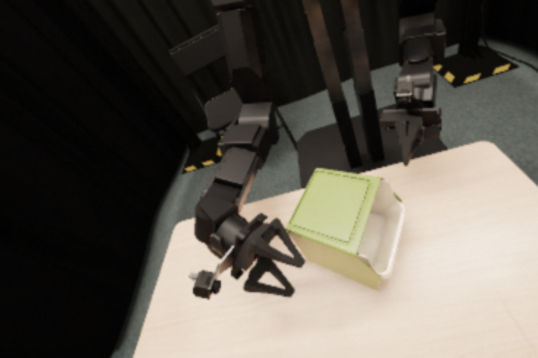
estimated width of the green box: 17 centimeters.
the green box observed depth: 38 centimeters.
